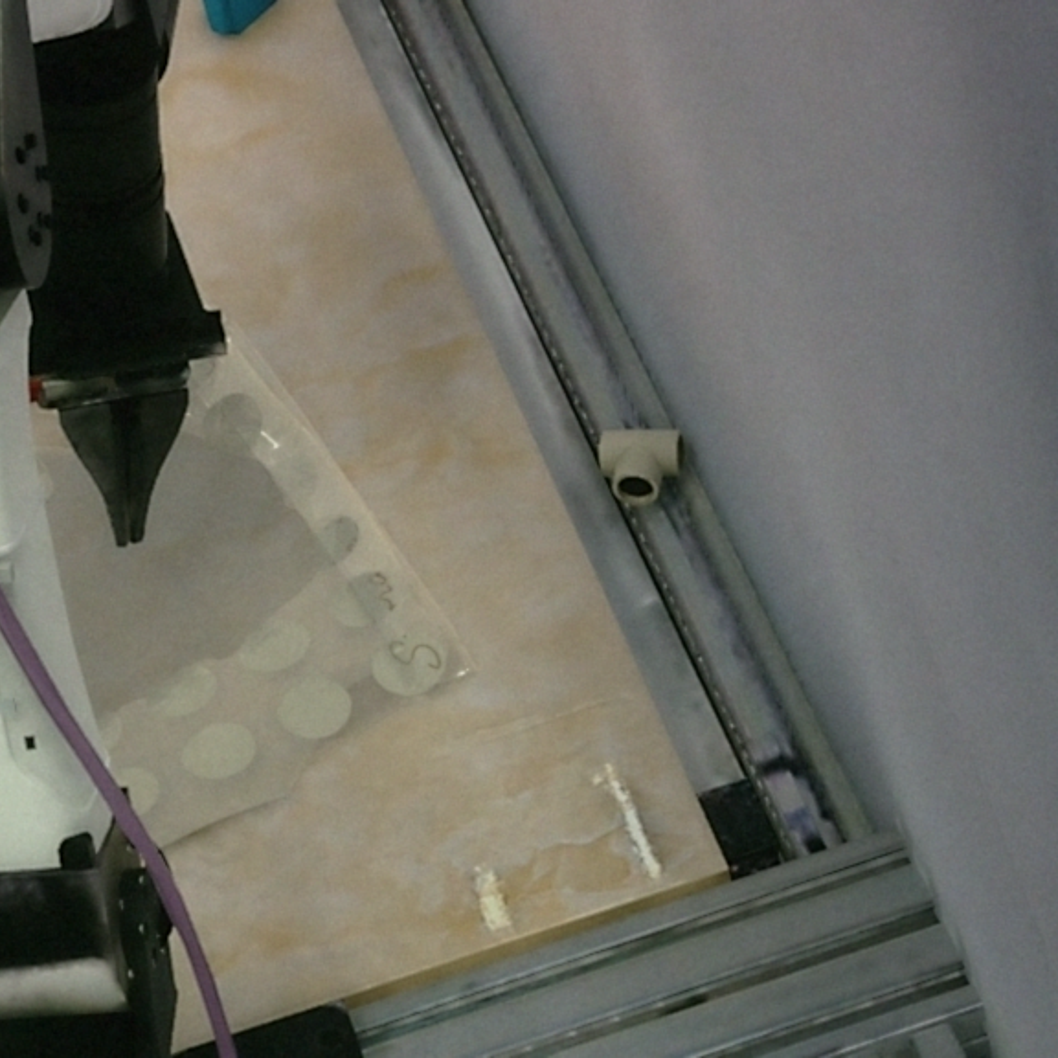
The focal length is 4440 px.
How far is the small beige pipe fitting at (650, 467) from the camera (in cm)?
185.0
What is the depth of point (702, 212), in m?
1.607
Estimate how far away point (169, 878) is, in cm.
146.2
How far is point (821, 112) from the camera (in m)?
1.307
